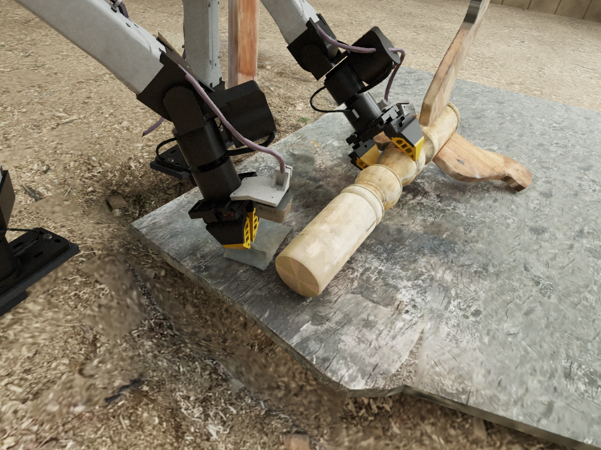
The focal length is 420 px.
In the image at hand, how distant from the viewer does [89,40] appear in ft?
1.368

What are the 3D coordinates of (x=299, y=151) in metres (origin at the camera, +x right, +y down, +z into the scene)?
(-0.001, -0.169, 0.955)

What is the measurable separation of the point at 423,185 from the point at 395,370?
476 millimetres

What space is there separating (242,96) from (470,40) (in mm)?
493

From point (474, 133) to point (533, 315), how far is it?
0.656 meters

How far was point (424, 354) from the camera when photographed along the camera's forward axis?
1.793 ft

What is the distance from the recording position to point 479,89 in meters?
1.442

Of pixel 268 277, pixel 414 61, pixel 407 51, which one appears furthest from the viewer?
pixel 407 51

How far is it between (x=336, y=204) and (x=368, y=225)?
0.192ft

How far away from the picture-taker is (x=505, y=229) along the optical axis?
0.792 metres

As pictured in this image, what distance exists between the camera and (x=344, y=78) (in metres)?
0.704

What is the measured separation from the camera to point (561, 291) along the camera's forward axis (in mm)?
671

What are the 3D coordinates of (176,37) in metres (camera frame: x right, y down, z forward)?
(-0.456, -0.692, 1.541)

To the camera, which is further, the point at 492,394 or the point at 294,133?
the point at 294,133

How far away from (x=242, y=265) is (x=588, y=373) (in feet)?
1.619

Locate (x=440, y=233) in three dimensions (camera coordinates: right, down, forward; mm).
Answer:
(254, 15, 761)

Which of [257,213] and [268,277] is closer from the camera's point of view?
[257,213]

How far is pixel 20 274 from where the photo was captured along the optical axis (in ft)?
1.865

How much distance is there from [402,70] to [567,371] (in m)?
1.241

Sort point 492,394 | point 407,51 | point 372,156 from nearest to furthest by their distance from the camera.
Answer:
point 492,394 < point 372,156 < point 407,51

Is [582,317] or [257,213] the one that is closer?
[257,213]

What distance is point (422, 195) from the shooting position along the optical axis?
856 millimetres

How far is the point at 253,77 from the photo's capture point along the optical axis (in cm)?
105.6
